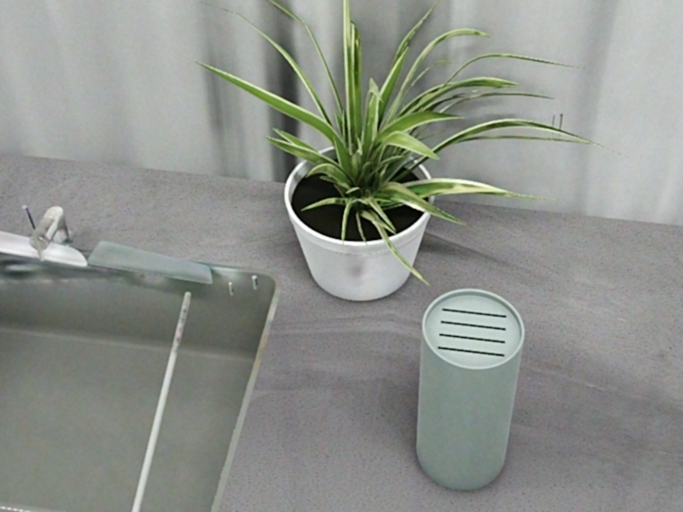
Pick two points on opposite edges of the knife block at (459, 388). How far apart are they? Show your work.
Physical size ≈ 9.7 cm
Endpoints: (419, 387), (515, 391)
Size in the image = √((515 - 419)² + (391 - 387)²) = 96 px
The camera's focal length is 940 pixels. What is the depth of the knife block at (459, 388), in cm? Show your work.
Depth = focal length × physical size / size in the image = 940 × 9.7 / 96 = 95.0 cm
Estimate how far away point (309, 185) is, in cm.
123.2
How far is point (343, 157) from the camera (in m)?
1.17
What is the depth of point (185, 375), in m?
1.37
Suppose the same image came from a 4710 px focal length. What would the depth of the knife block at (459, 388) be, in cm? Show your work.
Depth = focal length × physical size / size in the image = 4710 × 9.7 / 96 = 475.9 cm
